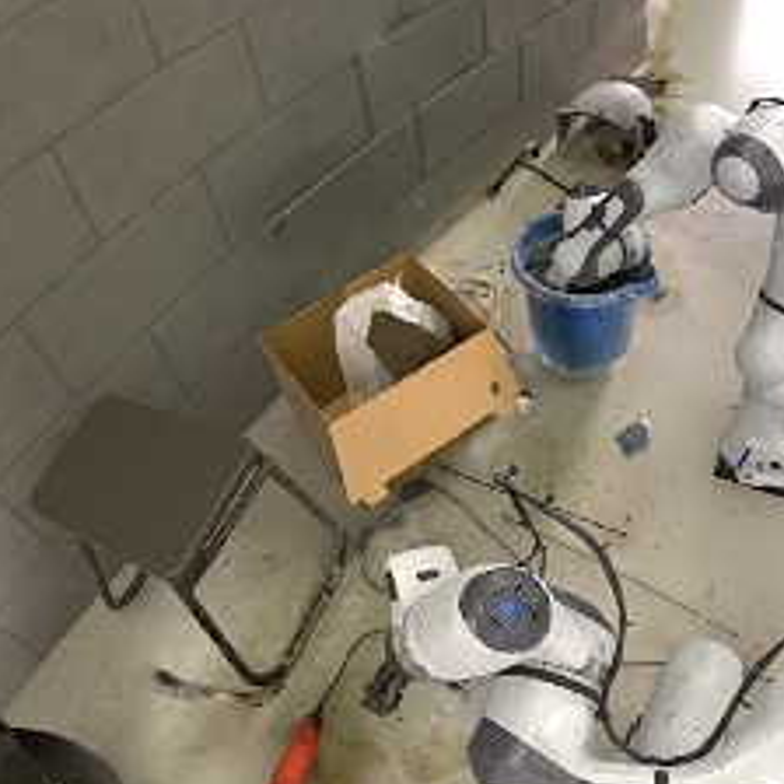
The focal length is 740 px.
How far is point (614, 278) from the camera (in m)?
1.562
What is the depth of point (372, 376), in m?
1.416
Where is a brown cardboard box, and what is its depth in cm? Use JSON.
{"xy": [407, 414], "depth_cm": 126.5}
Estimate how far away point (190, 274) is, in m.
1.242
